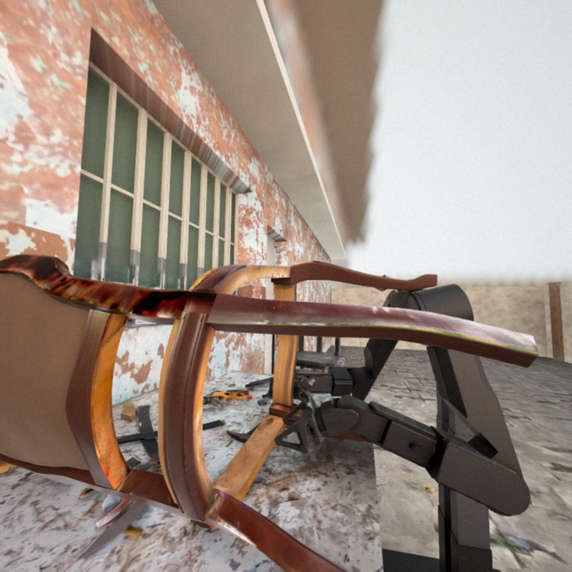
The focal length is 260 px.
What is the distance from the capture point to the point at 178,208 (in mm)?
1742

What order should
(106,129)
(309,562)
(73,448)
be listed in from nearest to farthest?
(309,562) < (73,448) < (106,129)

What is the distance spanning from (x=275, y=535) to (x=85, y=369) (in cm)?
40.8

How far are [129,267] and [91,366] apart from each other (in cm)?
105.2

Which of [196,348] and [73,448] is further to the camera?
[73,448]

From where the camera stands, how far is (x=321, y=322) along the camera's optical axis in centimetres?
33.5

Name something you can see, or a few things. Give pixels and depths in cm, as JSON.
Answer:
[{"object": "black strap", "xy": [144, 424], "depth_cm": 90.1}]

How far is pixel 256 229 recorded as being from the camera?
2555mm

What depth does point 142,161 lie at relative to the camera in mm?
1414

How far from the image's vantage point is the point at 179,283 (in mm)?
1725

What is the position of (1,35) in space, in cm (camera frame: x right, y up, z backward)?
(-83.4, 73.5, -76.1)

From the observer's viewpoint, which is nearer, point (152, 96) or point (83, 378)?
point (83, 378)

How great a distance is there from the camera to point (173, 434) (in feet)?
1.295

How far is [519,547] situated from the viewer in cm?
136.3

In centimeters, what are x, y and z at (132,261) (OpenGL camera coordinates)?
(-79.6, 12.5, -134.3)

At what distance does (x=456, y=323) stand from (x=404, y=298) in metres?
0.506

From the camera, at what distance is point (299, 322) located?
0.349m

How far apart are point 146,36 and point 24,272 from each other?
1.407 metres
